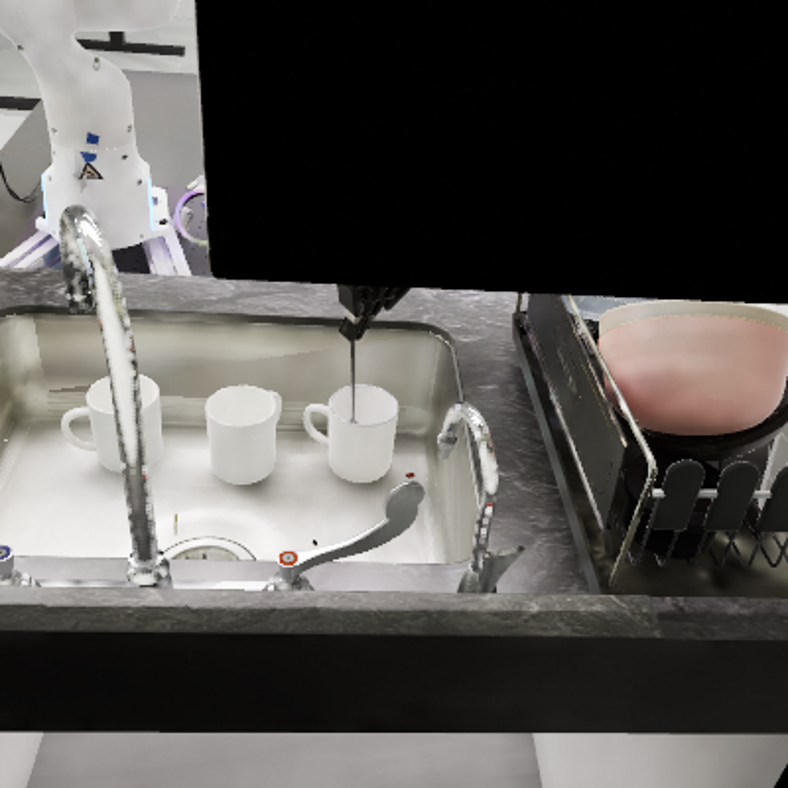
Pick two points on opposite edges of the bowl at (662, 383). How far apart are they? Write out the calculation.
Real span: about 12.9 cm
Opposite edges: (613, 375), (787, 375)
Span in the image = 787 - 613 = 174 px
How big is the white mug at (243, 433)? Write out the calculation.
Real span: about 11.2 cm
Opposite edges: (243, 386), (243, 484)
Span in the image = 484 - 386 = 98 px
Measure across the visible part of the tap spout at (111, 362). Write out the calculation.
Real span: about 22.7 cm
Opposite edges: (70, 205), (157, 534)
Span in the image = sqrt((157 - 70)^2 + (534 - 205)^2) = 340 px
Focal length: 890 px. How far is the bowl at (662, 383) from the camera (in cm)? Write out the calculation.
Distance from the camera = focal length * real span / span in the image = 890 * 12.9 / 174 = 66.0 cm
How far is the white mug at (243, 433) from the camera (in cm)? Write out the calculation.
Distance from the camera = focal length * real span / span in the image = 890 * 11.2 / 98 = 101.7 cm
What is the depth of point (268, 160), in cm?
38.3
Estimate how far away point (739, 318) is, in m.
0.650
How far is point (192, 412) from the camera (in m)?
1.105
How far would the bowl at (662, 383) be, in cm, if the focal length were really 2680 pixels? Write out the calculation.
Distance from the camera = focal length * real span / span in the image = 2680 * 12.9 / 174 = 198.7 cm
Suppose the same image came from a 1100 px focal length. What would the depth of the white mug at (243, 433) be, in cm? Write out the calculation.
Distance from the camera = focal length * real span / span in the image = 1100 * 11.2 / 98 = 125.7 cm
